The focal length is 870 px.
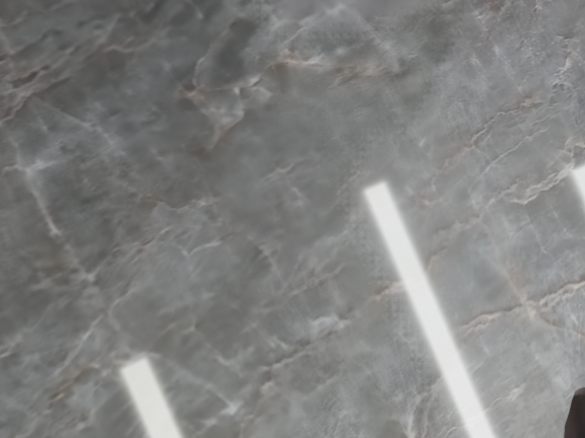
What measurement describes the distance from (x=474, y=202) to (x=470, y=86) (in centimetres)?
4.6

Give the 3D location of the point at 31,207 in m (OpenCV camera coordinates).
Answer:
(-0.078, -0.004, 0.261)

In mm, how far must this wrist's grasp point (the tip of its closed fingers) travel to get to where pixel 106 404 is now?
175

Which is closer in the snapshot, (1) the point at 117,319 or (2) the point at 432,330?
(1) the point at 117,319

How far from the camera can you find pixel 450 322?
1.023 feet

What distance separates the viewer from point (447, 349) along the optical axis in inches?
12.18

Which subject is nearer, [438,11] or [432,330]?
[432,330]

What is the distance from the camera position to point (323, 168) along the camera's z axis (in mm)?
303

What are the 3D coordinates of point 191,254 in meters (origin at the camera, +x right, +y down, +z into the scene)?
(-0.032, 0.012, 0.278)

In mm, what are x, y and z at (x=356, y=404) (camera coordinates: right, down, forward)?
(22, 62, 292)

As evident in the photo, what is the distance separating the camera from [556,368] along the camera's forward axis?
1.071ft

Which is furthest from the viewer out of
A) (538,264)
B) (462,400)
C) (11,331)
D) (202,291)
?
(538,264)

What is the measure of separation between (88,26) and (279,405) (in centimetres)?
13.6

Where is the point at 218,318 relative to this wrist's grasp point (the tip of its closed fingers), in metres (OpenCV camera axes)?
(-0.019, 0.012, 0.182)

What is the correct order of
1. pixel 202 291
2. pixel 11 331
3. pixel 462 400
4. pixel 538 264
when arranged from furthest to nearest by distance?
pixel 538 264 > pixel 462 400 > pixel 202 291 > pixel 11 331

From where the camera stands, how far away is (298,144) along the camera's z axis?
0.985 feet

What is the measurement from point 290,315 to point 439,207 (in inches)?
2.84

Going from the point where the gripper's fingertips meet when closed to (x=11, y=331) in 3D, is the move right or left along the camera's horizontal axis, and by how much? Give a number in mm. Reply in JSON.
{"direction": "left", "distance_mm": 76}

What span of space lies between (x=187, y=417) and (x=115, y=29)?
12.6 cm

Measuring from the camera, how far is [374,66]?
0.318 m

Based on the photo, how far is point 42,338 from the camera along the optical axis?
0.839 feet

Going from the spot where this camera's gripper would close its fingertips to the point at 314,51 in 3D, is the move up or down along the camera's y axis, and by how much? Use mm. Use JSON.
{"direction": "up", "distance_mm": 79}

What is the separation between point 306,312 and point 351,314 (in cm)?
1.7

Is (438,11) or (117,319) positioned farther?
(438,11)

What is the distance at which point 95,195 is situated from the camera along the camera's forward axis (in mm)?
270

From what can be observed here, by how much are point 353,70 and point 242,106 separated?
4.7 centimetres

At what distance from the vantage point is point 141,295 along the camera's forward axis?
0.270 m
